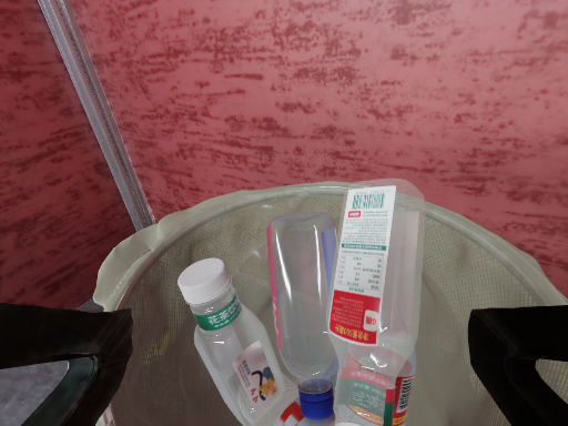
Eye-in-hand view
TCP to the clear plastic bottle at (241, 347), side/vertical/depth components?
left 41 mm, down 84 mm and forward 159 mm
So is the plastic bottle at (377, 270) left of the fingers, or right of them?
right
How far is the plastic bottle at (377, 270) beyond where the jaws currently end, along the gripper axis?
approx. 119 mm
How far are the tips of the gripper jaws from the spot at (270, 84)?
approx. 358 mm
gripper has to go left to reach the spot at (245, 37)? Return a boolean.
true
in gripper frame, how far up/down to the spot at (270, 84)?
up 195 mm
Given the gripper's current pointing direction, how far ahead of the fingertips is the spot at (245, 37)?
approx. 284 mm
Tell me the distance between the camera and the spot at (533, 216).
approx. 305 mm
